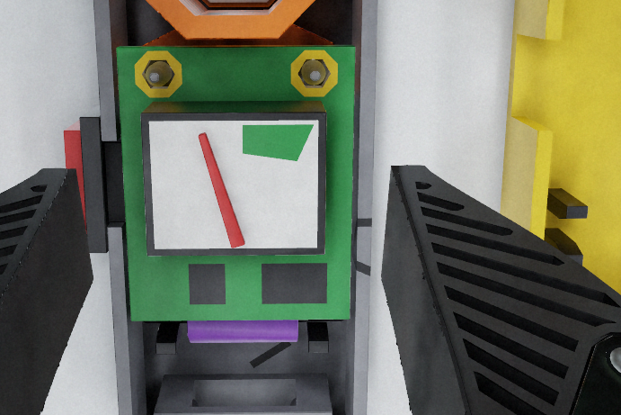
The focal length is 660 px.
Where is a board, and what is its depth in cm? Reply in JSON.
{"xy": [235, 219], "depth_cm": 16.0}
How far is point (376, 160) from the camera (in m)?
0.202
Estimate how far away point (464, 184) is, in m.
0.204
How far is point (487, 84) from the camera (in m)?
0.198
